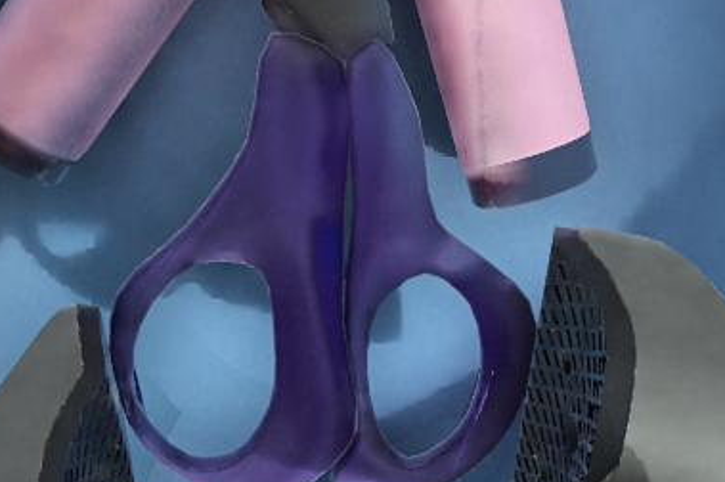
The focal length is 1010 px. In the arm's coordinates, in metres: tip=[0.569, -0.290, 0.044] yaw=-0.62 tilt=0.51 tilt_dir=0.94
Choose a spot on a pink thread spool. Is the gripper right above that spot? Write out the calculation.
Pink thread spool: pixel (515, 8)
Where the gripper would land: (323, 271)
Error right in the image: about 0.026 m
Error up in the image: about 0.038 m
Image right, in the arm's axes = (cos(yaw), sin(yaw)) = (cos(-0.62), sin(-0.62)) = (0.814, -0.581)
Image up, in the arm's axes = (-sin(yaw), cos(yaw)) = (0.581, 0.814)
Move = error right * image right + error up * image up = 0.026 * (0.814, -0.581) + 0.038 * (0.581, 0.814) = (0.043, 0.016) m
Goal = tip + move = (0.569, -0.290) + (0.043, 0.016) = (0.612, -0.274) m
Length of the move = sqrt(0.043^2 + 0.016^2) = 0.046 m
Lined up (within 0.02 m)? 0.046 >= 0.02, so no
